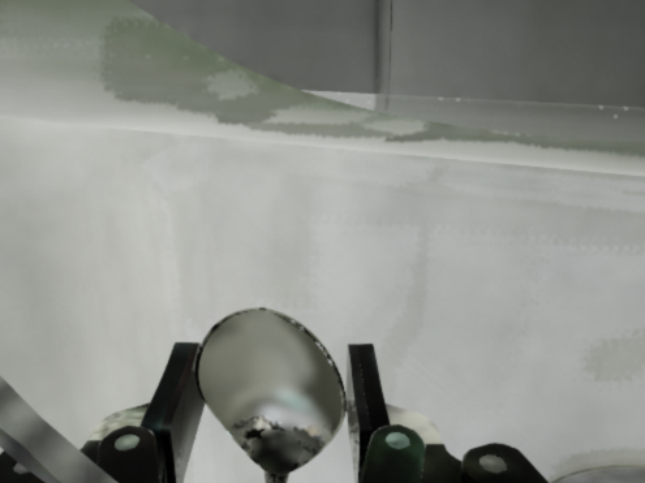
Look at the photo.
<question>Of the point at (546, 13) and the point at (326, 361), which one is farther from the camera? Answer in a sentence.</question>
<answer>It would be the point at (546, 13).</answer>
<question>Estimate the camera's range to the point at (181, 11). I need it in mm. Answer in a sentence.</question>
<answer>It's about 426 millimeters away.</answer>
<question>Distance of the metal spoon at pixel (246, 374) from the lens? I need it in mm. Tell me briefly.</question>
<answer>Estimated at 168 millimeters.</answer>
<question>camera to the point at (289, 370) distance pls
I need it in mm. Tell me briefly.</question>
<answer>Maybe 165 millimeters.</answer>
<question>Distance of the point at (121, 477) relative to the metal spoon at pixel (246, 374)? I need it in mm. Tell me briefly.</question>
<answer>roughly 55 millimeters</answer>
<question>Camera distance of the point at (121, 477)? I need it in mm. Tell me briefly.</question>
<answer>Approximately 116 millimeters.</answer>
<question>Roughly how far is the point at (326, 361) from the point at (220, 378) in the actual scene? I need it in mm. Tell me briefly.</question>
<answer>About 34 millimeters apart.</answer>
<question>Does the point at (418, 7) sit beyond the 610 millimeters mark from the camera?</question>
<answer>yes</answer>
